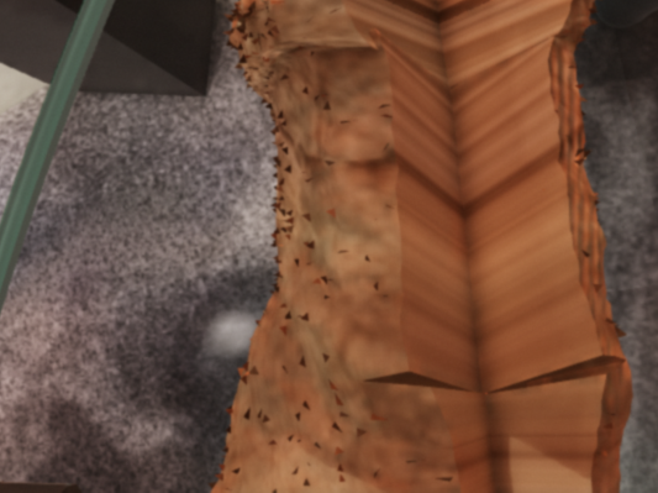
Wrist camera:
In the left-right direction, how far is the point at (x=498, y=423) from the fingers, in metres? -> 0.021 right
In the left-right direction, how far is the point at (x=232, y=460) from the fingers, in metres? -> 0.026 left
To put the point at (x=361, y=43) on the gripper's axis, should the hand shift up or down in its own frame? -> up
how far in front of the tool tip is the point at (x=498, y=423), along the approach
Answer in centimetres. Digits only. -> 2.1
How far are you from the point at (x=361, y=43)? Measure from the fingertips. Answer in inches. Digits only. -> 2.8
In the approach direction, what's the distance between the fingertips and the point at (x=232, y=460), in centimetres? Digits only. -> 3.0
